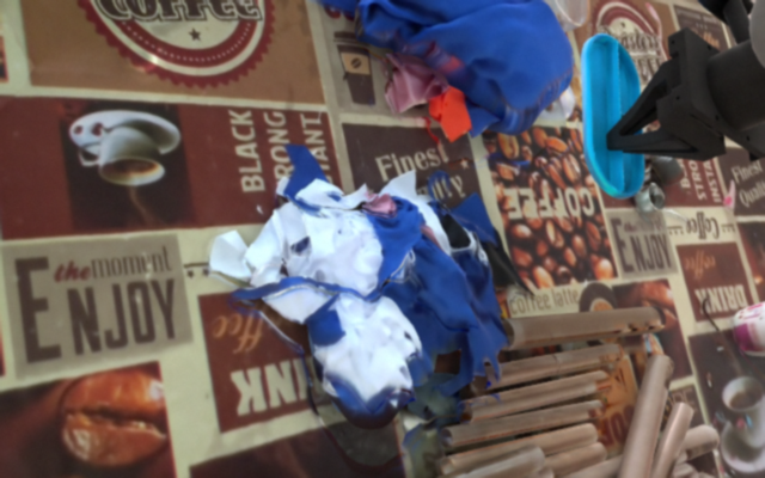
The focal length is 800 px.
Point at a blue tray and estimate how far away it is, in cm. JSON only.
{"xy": [603, 92], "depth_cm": 65.2}
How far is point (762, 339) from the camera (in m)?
0.956
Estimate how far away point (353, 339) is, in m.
0.583
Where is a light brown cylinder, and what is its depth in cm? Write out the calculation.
Pixel: (643, 429)
Opposite edges: (633, 414), (662, 421)
Span in the image = √((662 - 633)² + (421 - 414)²) = 30 px
Actual span ≈ 2.8 cm
Depth = focal length · actual span / span in the image = 800 · 2.8 / 30 = 74.7 cm
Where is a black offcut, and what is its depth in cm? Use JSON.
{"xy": [501, 276], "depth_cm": 73.2}
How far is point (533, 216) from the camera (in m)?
0.805
